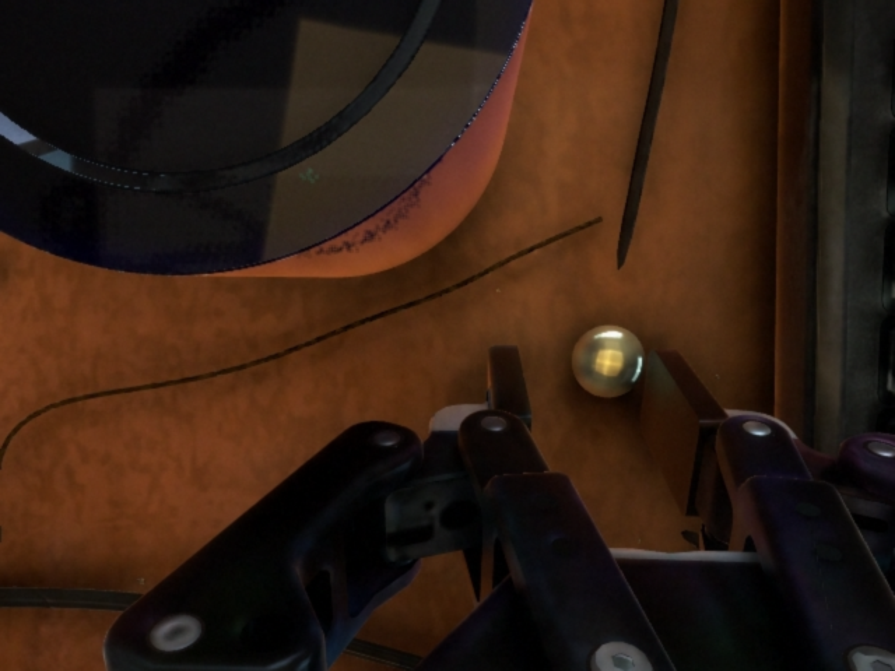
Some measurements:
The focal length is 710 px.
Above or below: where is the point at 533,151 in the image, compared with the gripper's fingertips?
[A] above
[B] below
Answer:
A
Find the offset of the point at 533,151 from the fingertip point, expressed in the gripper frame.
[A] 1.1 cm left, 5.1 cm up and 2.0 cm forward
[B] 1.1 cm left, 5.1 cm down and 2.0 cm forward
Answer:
A
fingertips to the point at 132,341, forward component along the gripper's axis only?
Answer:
0.8 cm.
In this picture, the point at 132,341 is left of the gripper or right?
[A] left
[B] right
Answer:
A
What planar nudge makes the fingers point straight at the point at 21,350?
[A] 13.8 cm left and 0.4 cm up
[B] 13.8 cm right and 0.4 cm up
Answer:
A
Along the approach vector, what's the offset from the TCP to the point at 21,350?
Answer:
0.8 cm.
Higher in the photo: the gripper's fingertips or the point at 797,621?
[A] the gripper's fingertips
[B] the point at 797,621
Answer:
A
